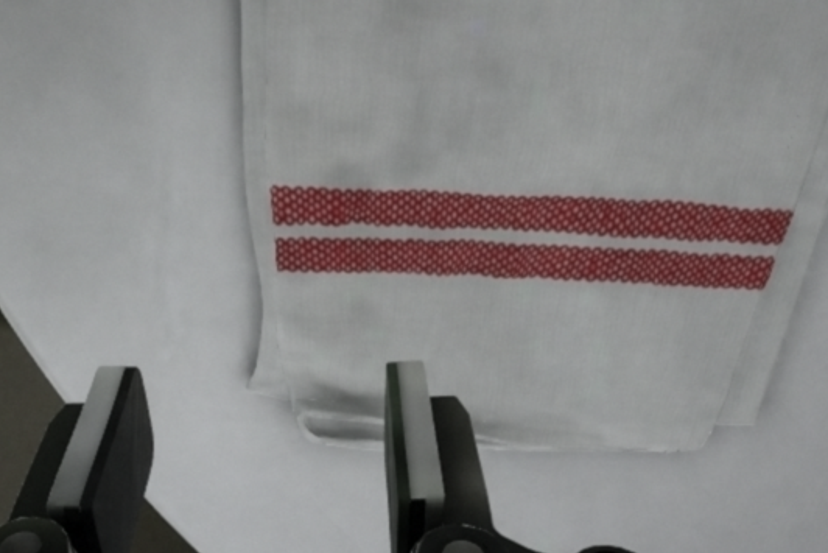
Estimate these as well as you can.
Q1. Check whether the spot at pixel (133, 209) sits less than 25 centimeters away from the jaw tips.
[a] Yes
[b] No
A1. a

